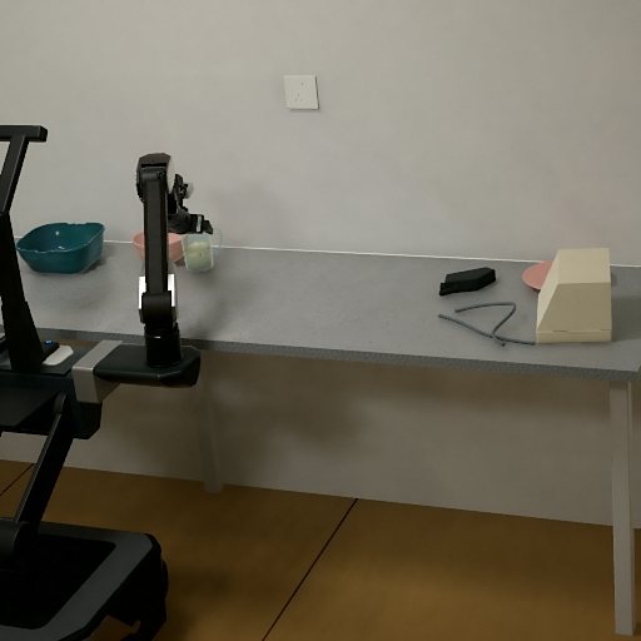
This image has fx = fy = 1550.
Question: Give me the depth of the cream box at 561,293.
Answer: roughly 3.31 meters

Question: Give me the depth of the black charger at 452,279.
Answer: roughly 3.66 meters

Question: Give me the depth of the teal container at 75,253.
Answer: roughly 3.98 meters

